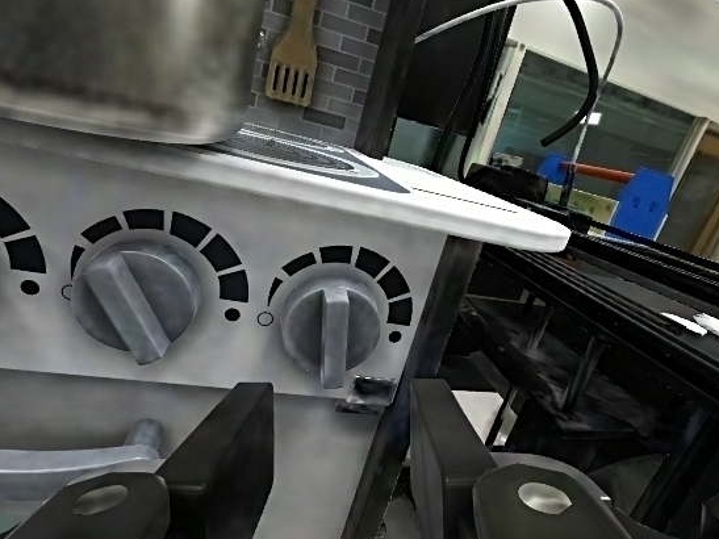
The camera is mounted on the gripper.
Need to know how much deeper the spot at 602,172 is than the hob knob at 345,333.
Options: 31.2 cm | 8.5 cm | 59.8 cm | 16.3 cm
59.8 cm
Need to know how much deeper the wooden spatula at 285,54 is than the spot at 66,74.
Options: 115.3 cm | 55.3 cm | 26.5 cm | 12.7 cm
26.5 cm
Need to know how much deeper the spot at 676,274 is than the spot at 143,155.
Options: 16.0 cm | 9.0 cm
16.0 cm
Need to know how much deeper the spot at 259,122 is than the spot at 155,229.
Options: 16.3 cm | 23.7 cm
23.7 cm
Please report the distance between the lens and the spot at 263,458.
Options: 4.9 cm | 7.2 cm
7.2 cm
